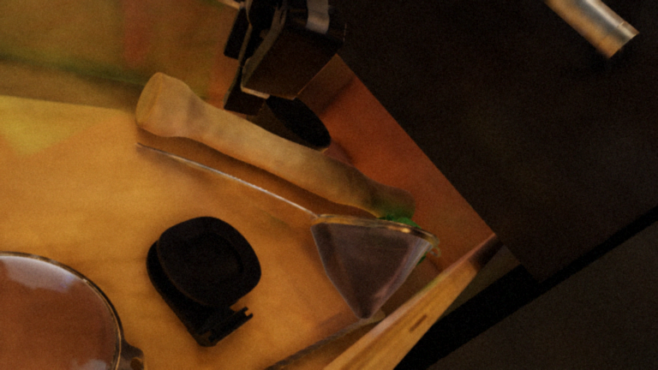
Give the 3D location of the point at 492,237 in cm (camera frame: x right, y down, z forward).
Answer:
(14.0, 4.5, 36.9)

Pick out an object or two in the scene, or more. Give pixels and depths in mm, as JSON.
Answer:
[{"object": "conical strainer", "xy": [367, 276], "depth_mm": 302}, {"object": "wooden muddler", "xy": [295, 164], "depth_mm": 348}, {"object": "black round lid", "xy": [209, 286], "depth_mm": 216}]

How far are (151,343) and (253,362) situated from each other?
0.179 feet

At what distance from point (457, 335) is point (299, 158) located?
176mm

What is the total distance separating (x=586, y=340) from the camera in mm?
241

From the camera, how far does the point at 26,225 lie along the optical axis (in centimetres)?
18.9

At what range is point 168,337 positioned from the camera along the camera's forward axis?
19.9cm

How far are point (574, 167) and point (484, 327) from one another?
0.395ft

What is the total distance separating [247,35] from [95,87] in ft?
0.44

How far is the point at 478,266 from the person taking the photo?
0.29 meters

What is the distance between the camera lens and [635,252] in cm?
22.9

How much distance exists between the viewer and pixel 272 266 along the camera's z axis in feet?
0.94

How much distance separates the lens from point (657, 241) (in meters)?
0.22

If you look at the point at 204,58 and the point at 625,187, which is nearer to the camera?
the point at 625,187

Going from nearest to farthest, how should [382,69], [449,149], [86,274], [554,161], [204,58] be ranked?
[86,274] → [554,161] → [449,149] → [382,69] → [204,58]

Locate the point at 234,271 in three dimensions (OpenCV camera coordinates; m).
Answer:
(-0.053, 0.048, 0.241)

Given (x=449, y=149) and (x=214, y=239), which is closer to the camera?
(x=214, y=239)

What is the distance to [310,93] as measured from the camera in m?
0.49
